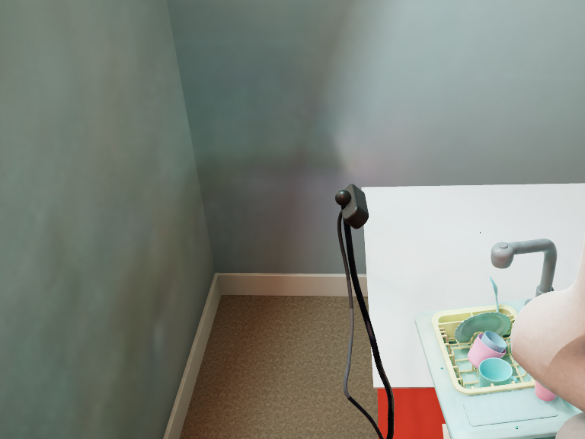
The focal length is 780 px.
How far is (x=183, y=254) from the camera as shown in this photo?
2.27m

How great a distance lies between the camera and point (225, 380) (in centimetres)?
236.5

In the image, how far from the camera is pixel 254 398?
229.7 centimetres

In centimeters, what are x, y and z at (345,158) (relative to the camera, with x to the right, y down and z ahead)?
(15.8, -18.3, 233.4)

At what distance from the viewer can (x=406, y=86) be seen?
7.140ft

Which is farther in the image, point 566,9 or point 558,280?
point 566,9

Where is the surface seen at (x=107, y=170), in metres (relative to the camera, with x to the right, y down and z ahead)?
(-0.400, -0.106, 1.698)

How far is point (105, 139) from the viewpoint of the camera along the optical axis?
1689 millimetres

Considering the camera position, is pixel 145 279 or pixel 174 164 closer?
pixel 145 279

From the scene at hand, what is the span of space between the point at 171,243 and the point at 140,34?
0.57 metres

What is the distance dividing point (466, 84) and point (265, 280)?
946 millimetres

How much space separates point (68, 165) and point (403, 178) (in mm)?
1140

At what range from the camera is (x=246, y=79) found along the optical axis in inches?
87.55

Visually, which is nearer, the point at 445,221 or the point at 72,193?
the point at 72,193

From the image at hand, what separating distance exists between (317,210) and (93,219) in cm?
96.5

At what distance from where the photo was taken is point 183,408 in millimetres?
2234

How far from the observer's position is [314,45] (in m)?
2.14
